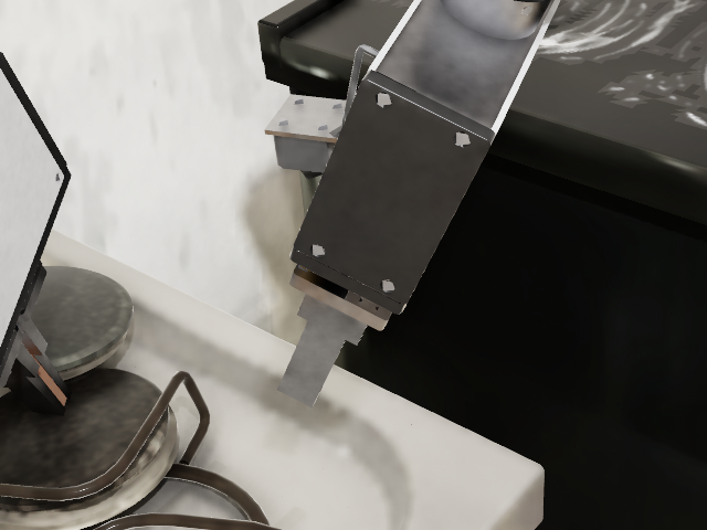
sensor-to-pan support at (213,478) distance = 600 millimetres
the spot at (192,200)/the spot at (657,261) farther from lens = The spot at (192,200)
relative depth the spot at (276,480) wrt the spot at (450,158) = 218 millimetres
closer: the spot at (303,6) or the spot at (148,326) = The spot at (148,326)
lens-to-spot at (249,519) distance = 593 millimetres
